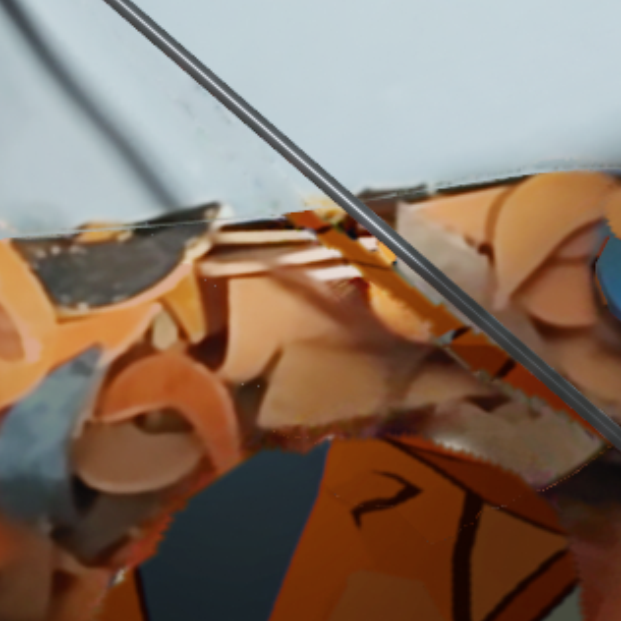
Operator: The spot at pixel 215,476 is how far from the spot at pixel 42,321, in metres? A rough figure will do.
Robot: 0.1
Operator: Find the distance between the spot at pixel 460,168 and the camera. Use metres. A rough figure will do.
Robot: 1.5
Operator: The spot at pixel 215,476 — depth, in metres? A rough figure will do.
Robot: 1.4
Operator: What is the true 3D distance from the spot at pixel 460,168 to the spot at pixel 205,329, in metres? A rough figure will do.
Robot: 0.1
Operator: Say how far the spot at pixel 61,274 is from the spot at pixel 211,6. Use metres. A rough figure will do.
Robot: 0.1
